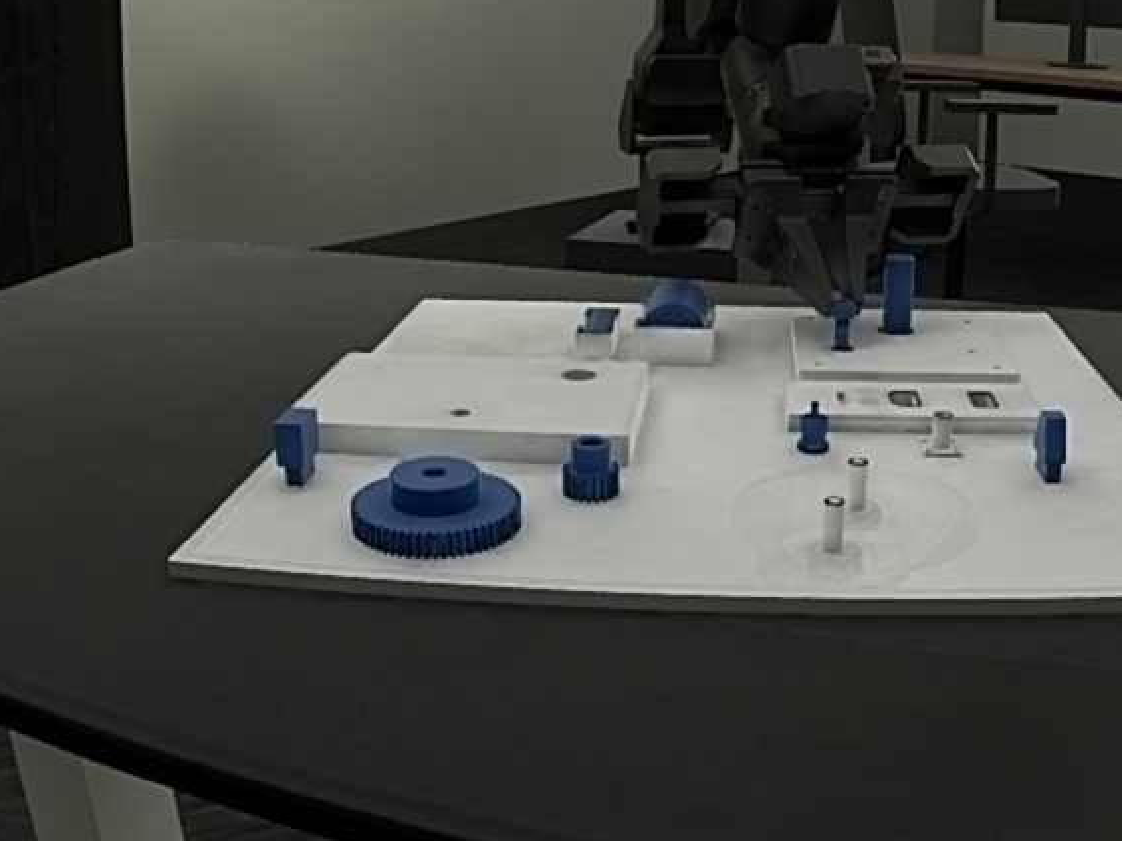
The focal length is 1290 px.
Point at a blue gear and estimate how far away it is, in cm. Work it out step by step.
Position in the image: (385, 518)
Endpoints: (350, 508), (520, 508)
Span in pixels = 520 - 350 = 170 px
Actual span ≈ 6.1 cm
Distance from the camera = focal length × actual span / span in pixels = 1290 × 6.1 / 170 = 46.3 cm
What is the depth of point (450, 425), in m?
0.527
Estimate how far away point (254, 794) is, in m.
0.325
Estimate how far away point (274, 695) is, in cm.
35.0
